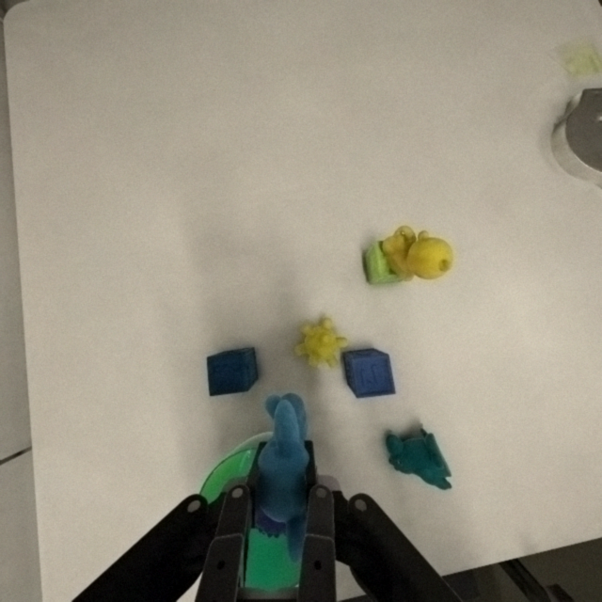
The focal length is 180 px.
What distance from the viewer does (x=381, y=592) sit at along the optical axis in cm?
7.3

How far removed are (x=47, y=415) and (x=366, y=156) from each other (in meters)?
0.72

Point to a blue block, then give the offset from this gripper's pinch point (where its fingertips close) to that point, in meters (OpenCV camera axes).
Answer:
(367, 367), offset (0.102, -0.022, 0.117)

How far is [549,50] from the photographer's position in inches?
13.98

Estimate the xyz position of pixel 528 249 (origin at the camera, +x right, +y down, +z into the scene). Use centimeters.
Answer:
(39.4, -8.9, 31.7)

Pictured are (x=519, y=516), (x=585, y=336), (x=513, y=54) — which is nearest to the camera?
(x=519, y=516)

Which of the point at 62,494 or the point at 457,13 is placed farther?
the point at 457,13

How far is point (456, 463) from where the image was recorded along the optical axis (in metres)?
0.28

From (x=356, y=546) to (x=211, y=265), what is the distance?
35.3 centimetres

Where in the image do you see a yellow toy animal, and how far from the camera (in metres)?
(411, 254), 0.208 metres

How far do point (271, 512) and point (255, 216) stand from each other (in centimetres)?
36.4

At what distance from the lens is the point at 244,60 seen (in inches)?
14.53

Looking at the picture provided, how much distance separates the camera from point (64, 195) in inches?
13.68

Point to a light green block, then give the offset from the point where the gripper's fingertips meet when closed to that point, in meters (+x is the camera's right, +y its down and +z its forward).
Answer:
[387, 274], offset (0.135, -0.152, 0.128)

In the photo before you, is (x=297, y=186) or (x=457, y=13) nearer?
(x=297, y=186)

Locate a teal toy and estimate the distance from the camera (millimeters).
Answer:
(423, 456), 247 millimeters

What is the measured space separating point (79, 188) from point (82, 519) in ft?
1.87

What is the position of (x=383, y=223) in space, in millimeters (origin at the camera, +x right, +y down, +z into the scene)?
(148, -139, 328)

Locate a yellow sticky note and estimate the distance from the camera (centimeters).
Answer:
(581, 53), 35.3 centimeters

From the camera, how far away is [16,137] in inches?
14.28

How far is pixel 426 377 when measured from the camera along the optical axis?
299 mm

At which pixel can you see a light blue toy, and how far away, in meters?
(277,490), 0.100 meters

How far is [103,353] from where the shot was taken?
0.32 meters
